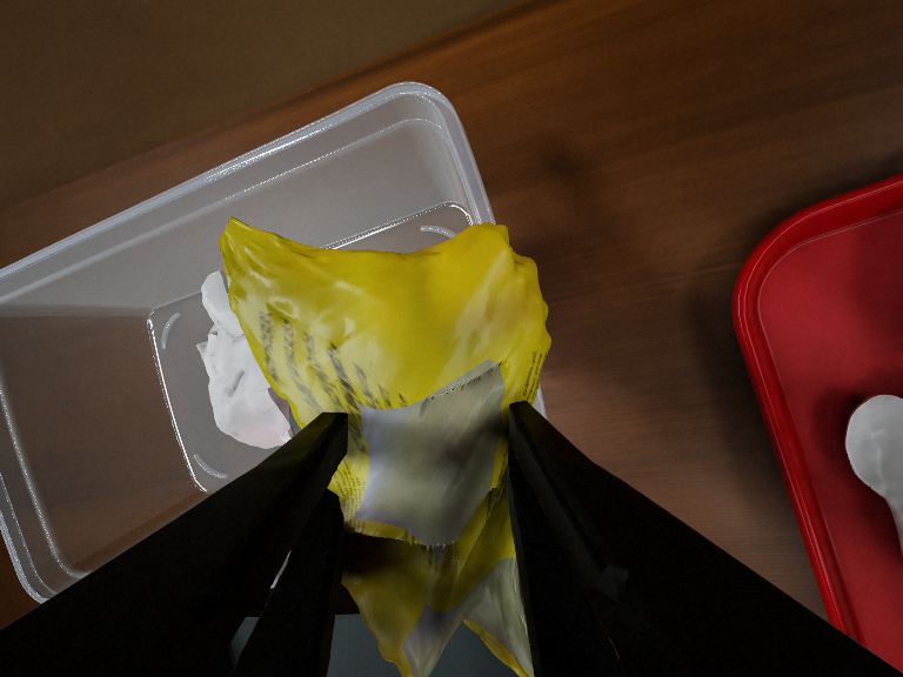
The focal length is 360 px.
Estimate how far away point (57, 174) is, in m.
0.29
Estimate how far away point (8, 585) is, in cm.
37.9
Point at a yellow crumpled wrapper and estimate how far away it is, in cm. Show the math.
Position in the image: (473, 328)
Edge pixels: (376, 639), (385, 251)
Apparent size = √((385 − 376)² + (639 − 251)²) = 388 px
True size ≈ 8.8 cm
Depth = focal length × true size / apparent size = 360 × 8.8 / 388 = 8.2 cm
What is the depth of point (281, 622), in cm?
6.7
